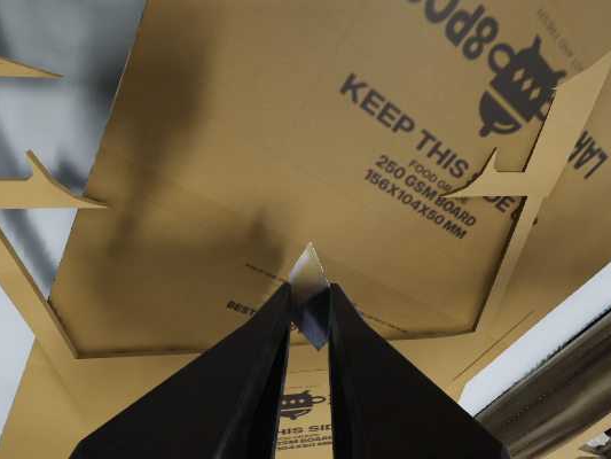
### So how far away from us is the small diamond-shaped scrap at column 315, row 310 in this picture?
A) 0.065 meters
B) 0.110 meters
B

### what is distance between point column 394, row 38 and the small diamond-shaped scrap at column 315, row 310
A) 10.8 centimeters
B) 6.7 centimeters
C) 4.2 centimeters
A

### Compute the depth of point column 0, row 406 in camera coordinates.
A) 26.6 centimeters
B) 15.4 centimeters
A

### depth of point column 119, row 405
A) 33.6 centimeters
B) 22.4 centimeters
B

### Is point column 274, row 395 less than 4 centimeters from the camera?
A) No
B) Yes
A

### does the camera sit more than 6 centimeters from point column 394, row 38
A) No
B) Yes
B

